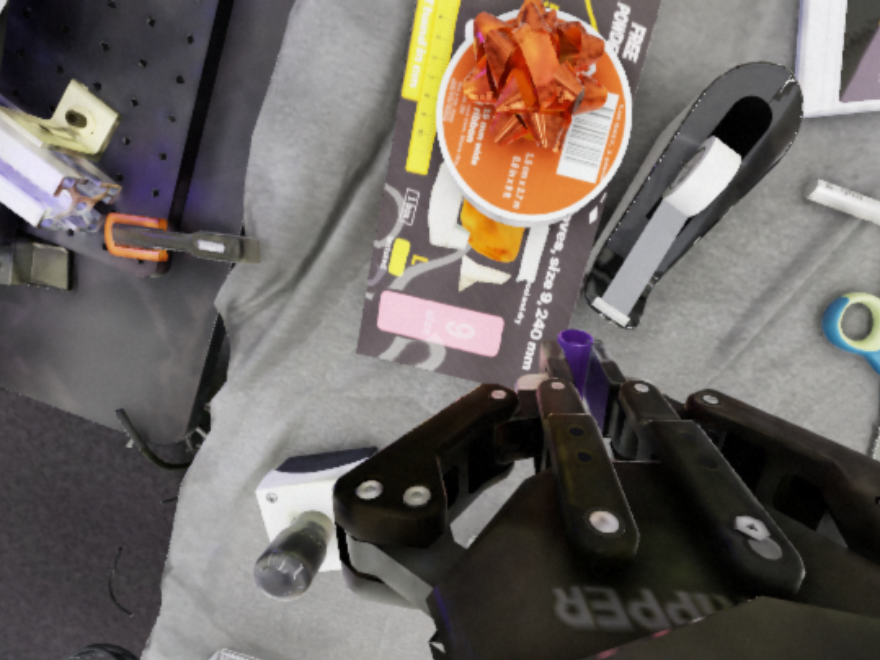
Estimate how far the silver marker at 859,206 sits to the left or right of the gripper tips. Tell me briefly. 220 millimeters to the right, roughly.
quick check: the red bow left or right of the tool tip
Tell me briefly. Should be left.
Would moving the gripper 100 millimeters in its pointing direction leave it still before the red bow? no
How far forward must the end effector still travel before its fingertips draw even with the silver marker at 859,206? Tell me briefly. Roughly 148 millimeters.
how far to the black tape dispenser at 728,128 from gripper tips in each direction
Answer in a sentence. I'd say 120 millimeters to the right, 96 millimeters up and 149 millimeters forward.
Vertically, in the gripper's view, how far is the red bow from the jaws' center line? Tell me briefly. 116 millimeters up in the wrist view.
